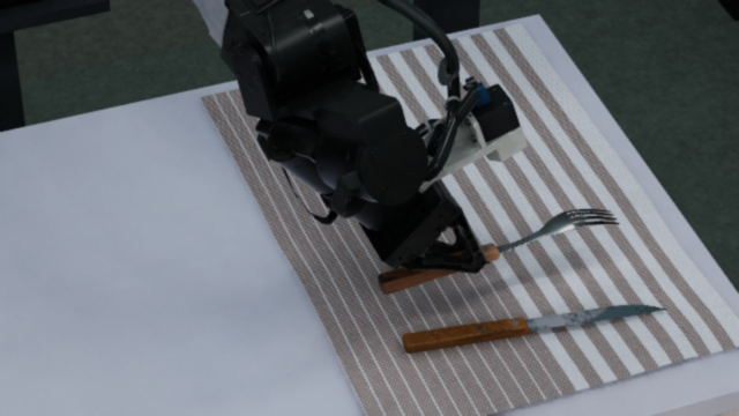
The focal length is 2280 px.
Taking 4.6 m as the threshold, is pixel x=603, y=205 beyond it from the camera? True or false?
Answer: false
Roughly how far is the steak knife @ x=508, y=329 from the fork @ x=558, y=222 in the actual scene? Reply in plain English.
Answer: Approximately 0.09 m.
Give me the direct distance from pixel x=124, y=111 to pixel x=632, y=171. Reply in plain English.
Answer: roughly 0.44 m
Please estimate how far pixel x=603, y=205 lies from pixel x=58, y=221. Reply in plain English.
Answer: 0.45 m or so.
